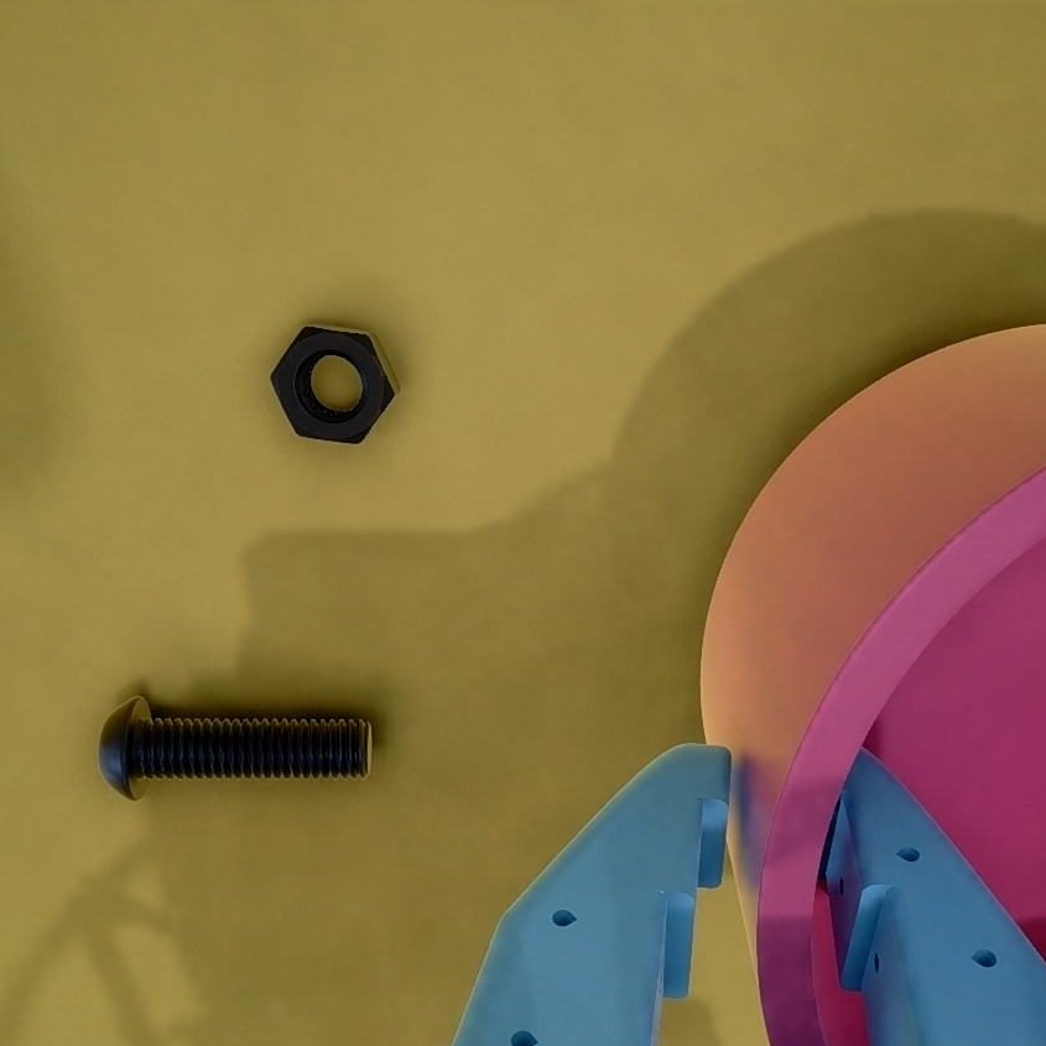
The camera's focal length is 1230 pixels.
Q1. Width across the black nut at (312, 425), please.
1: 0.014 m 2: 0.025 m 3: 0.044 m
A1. 1

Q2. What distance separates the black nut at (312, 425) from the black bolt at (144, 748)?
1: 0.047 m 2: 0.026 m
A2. 1

